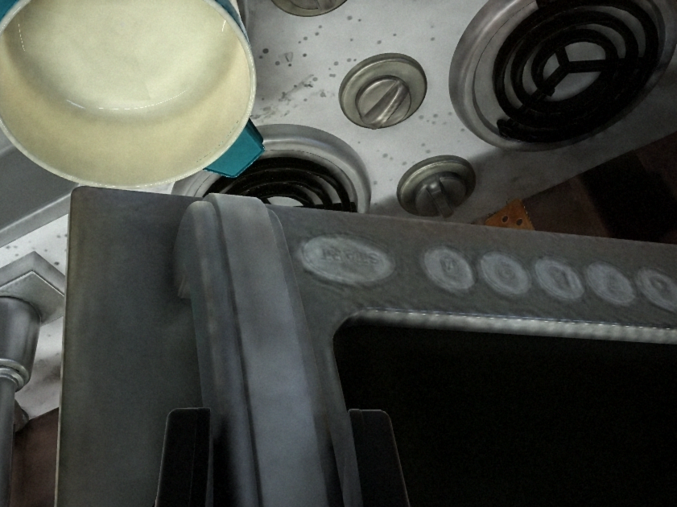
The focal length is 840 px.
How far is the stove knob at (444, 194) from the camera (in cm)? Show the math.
True size: about 3.5 cm
Edges: (413, 190), (464, 197)
Size in pixels = sqrt((464 - 413)^2 + (197 - 190)^2) = 51 px
Depth = focal length * true size / size in pixels = 840 * 3.5 / 51 = 57.6 cm
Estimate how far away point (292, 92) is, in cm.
50.0
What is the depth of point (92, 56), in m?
0.440
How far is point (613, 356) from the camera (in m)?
0.223
